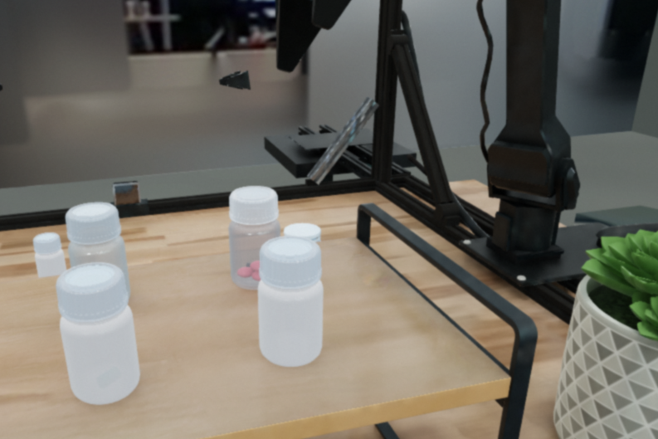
- Tell me if the small white medicine bottle seen at column 87, row 350 would slide into a 0.56 inches opening without touching the sides. Write 1 for yes and 0 for no.
- 0
